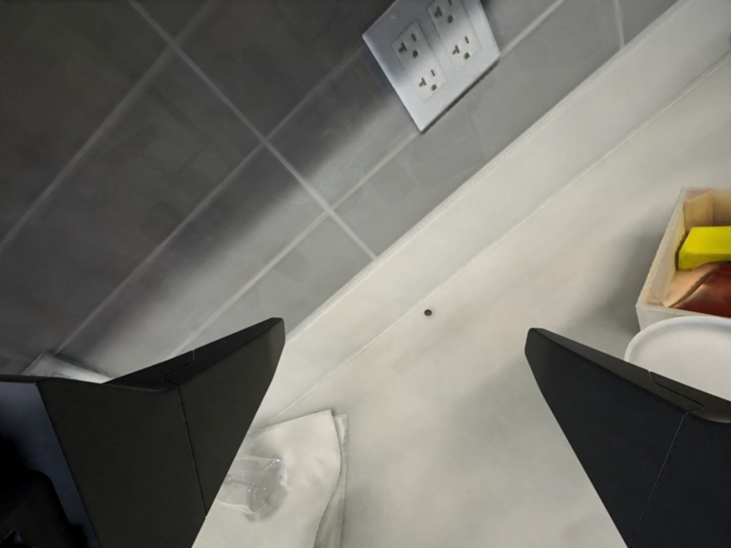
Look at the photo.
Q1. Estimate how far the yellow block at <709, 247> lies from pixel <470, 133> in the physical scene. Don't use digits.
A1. twenty-five centimetres

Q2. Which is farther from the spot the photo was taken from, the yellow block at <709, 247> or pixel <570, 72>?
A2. pixel <570, 72>

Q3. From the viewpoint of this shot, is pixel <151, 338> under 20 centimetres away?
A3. no

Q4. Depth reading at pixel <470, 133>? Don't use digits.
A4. thirty-eight centimetres

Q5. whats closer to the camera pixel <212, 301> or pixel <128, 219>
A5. pixel <128, 219>

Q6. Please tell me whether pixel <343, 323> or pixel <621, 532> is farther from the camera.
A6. pixel <343, 323>

